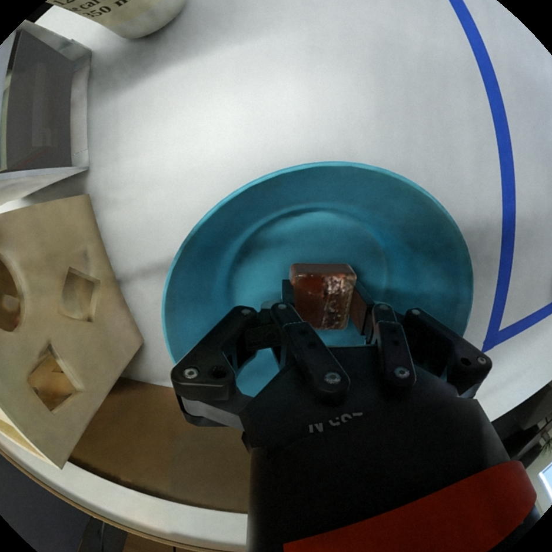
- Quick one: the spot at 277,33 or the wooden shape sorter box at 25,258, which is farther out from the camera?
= spot at 277,33
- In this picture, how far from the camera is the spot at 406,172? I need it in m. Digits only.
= 0.149
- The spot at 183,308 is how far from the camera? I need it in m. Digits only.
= 0.127
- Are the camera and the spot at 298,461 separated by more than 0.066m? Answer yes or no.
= No
